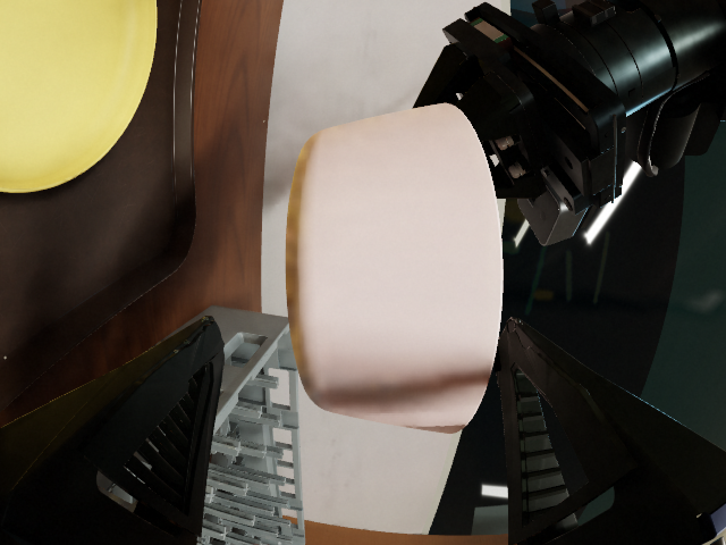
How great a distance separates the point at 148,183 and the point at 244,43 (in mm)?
243

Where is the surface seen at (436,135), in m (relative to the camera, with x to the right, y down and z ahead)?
(0.018, -0.034, 0.078)

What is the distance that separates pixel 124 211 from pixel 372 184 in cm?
22.3

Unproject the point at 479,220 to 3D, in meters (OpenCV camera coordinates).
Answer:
(0.024, -0.011, 0.068)

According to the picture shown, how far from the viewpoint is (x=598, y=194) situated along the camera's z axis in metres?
0.119

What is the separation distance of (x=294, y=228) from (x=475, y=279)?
4.2 centimetres

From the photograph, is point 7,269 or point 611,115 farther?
point 7,269

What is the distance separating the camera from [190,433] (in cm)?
7.4

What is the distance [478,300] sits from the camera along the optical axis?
68 mm

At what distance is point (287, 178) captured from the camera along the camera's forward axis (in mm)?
488

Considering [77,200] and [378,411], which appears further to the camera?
[77,200]

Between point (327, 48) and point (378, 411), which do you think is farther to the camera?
point (327, 48)

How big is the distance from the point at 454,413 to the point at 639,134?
20.4 cm

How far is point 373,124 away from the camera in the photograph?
89 millimetres

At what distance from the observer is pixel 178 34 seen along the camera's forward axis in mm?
215

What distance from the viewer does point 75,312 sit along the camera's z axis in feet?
0.537

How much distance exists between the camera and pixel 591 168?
101 millimetres
